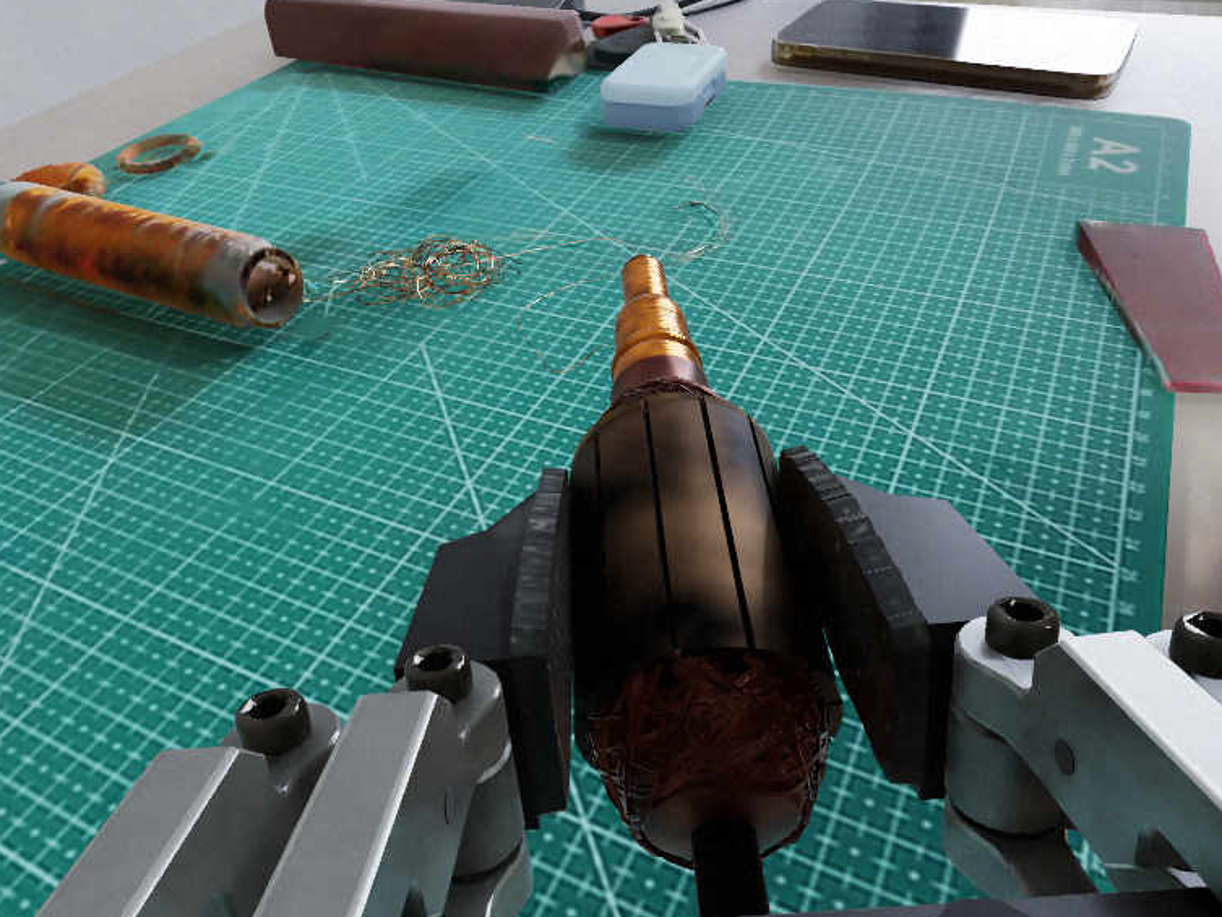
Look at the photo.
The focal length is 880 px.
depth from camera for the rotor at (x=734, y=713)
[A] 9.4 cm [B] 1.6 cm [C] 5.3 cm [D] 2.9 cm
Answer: [A]
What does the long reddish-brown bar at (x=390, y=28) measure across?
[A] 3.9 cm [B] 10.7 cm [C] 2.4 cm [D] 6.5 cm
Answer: [A]
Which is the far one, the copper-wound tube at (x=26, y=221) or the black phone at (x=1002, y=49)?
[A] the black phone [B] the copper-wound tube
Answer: [A]
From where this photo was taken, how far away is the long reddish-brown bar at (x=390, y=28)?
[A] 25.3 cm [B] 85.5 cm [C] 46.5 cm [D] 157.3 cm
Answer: [C]
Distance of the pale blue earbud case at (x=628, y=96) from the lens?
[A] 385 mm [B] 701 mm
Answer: [A]
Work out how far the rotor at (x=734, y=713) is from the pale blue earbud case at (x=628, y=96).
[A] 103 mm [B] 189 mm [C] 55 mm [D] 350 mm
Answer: [D]
